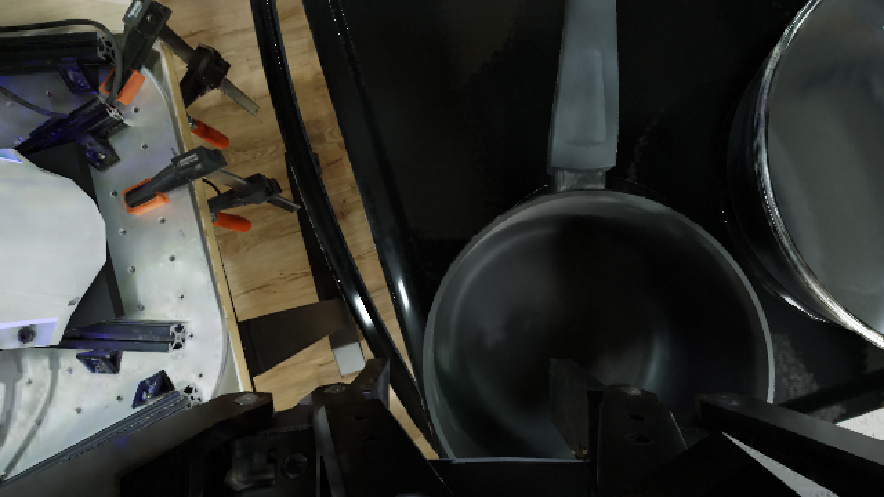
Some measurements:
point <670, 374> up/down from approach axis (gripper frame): Down: 35 mm.
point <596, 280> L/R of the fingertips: Right.
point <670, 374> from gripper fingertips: 211 mm.
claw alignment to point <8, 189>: Left: 347 mm / up: 102 mm.
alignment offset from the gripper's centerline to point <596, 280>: Right: 106 mm / up: 31 mm.
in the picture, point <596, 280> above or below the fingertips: Above.
